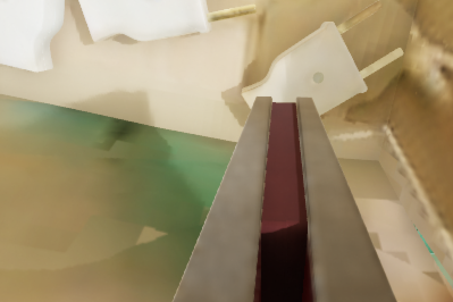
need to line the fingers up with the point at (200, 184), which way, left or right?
Left
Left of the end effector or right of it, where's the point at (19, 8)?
Left
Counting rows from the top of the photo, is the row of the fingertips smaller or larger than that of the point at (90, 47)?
Larger
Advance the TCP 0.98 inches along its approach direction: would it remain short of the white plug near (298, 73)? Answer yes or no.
Yes
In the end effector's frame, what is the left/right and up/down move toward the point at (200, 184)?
Left by 1.2 inches; down by 1.4 inches
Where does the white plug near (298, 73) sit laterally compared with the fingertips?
Right by 0.2 inches
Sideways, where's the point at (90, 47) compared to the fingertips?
Left by 3.0 inches
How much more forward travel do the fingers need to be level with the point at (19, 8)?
About 2.2 inches
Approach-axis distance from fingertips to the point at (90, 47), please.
About 2.8 inches
